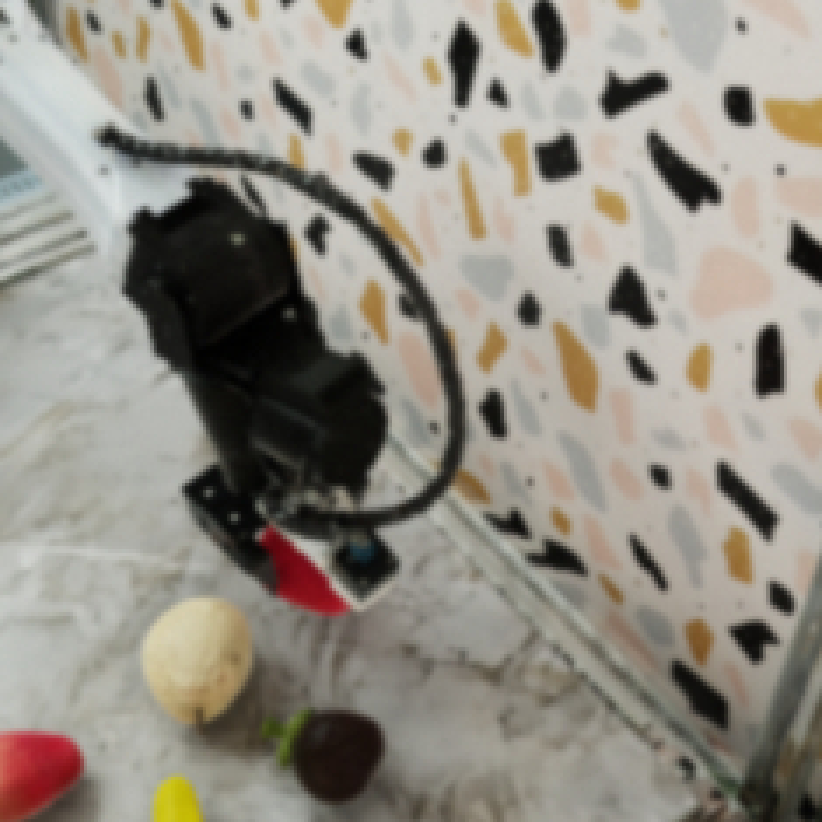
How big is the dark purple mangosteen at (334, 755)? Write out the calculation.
Real size ~ 6.5 cm
Endpoints: (277, 755), (383, 755)
Size in the image = 383 - 277 = 106 px
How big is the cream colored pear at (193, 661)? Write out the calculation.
Real size ~ 7.7 cm
Endpoints: (159, 702), (237, 609)
Size in the image = sqrt((237 - 159)**2 + (702 - 609)**2) = 121 px
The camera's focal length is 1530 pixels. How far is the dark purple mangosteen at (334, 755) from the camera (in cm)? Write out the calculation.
Distance from the camera = focal length * real size / size in the image = 1530 * 6.5 / 106 = 93.8 cm
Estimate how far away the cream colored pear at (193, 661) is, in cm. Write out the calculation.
Distance from the camera = focal length * real size / size in the image = 1530 * 7.7 / 121 = 97.4 cm
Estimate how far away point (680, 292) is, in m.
0.888
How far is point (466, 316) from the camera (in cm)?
110.4
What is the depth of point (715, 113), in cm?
80.3
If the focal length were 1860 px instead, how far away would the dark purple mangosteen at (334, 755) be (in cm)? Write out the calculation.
Distance from the camera = focal length * real size / size in the image = 1860 * 6.5 / 106 = 114.1 cm
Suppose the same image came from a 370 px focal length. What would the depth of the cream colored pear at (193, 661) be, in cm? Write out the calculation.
Distance from the camera = focal length * real size / size in the image = 370 * 7.7 / 121 = 23.5 cm
